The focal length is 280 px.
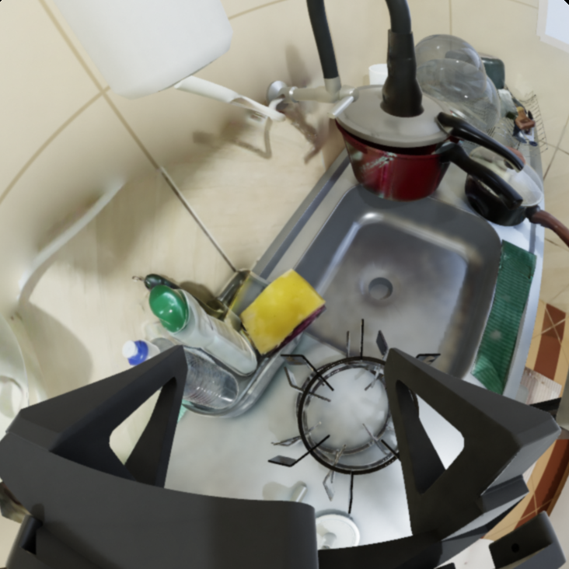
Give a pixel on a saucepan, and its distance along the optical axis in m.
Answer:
[476,194], 0.456 m

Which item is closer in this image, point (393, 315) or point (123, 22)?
point (123, 22)

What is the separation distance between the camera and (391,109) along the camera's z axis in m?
0.26

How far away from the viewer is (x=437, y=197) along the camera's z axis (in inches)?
21.11

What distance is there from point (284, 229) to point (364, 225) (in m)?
0.23

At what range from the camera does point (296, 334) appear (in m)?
0.40

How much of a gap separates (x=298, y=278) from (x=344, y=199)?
0.917ft

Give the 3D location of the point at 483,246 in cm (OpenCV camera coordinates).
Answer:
(44.8, -8.9, 51.1)

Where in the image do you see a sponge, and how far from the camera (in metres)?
(280, 313), 0.407 metres

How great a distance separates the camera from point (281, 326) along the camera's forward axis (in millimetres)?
398

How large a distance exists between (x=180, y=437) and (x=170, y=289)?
0.34 m

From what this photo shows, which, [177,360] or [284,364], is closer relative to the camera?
[177,360]

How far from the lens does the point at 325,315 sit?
59.1 centimetres

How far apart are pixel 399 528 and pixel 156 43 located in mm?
616

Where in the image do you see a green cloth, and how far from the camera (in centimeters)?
[493, 341], 37.0 centimeters

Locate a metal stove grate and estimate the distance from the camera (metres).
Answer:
(387,420), 0.360 metres

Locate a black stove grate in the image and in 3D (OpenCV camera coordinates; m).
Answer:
(293, 361), at (0.011, 0.095, 0.335)

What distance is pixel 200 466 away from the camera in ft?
1.31

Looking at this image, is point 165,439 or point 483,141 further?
point 483,141

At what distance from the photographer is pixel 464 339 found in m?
0.46

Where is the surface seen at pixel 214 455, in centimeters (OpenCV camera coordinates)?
(-12.1, 29.5, 40.6)

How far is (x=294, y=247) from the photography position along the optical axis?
1.856ft
